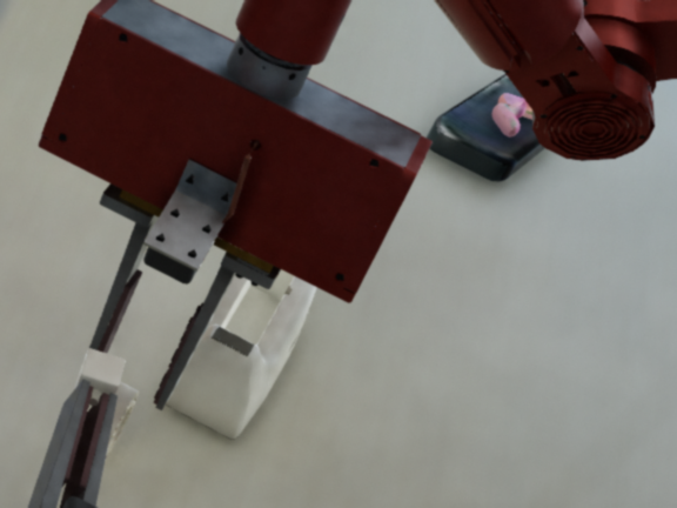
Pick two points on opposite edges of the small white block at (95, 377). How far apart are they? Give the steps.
True size: about 1.8 cm
Endpoints: (78, 372), (118, 385)
Apparent size = sqrt((118 - 78)^2 + (385 - 372)^2) = 42 px
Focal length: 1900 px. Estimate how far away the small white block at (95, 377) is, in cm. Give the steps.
Distance from the camera = focal length * true size / apparent size = 1900 * 1.8 / 42 = 81.4 cm
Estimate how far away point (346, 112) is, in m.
0.860
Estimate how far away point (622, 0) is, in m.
0.994
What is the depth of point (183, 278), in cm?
85.7
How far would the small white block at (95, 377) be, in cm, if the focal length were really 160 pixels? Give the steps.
Distance from the camera = focal length * true size / apparent size = 160 * 1.8 / 42 = 6.9 cm
